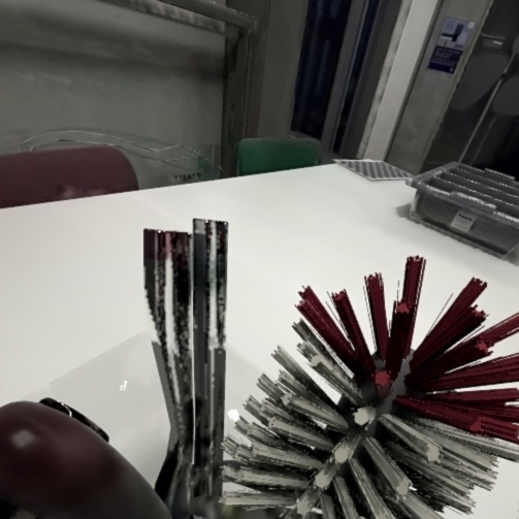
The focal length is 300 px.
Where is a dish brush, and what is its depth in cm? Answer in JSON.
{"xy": [356, 474], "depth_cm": 7.0}
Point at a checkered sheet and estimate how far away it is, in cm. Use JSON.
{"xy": [381, 172], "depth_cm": 114.3}
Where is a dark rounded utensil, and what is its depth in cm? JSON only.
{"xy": [11, 455], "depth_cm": 4.4}
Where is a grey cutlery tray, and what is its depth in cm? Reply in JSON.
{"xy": [468, 190], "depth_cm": 78.6}
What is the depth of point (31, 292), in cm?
35.2
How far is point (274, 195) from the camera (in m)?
0.755
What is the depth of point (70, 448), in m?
0.049
